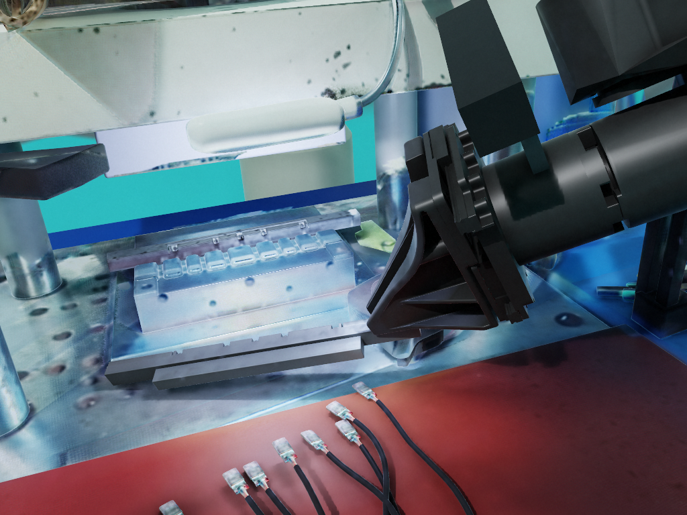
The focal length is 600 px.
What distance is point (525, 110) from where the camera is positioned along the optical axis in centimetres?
22.9

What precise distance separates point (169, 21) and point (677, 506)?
0.349 meters

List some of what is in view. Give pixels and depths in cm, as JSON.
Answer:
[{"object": "white lamp", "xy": [204, 133], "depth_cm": 29.7}, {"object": "black cable", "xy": [343, 426], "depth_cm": 35.9}, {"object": "grey metal bar", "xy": [185, 371], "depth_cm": 40.1}]

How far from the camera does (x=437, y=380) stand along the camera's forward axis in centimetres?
40.1

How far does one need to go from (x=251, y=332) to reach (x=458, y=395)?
16.2 centimetres

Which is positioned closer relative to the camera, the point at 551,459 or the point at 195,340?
the point at 551,459

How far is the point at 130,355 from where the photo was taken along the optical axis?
0.430 metres

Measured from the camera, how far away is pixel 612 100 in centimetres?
28.4

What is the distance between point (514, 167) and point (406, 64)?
3.55 inches

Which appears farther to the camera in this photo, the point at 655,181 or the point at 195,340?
the point at 195,340

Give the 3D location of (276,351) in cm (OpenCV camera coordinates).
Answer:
(-4.4, 6.1, 39.3)

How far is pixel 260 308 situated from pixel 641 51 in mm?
319

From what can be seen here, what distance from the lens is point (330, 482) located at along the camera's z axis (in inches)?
12.86

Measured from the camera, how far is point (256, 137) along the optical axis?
0.999 ft

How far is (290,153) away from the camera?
3.427 ft

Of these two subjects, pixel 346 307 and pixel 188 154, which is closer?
pixel 188 154

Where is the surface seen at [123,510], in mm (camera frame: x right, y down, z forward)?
(-117, 135, 318)

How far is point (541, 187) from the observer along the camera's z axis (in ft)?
0.946
